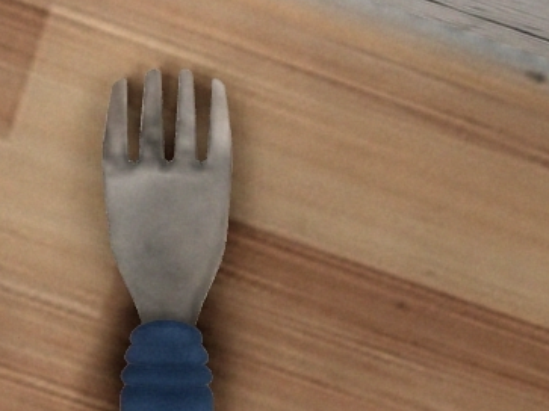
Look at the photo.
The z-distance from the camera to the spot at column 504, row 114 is 13.5 cm.
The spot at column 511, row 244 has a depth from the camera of 13.7 cm.
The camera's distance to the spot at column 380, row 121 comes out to 13.2 cm.
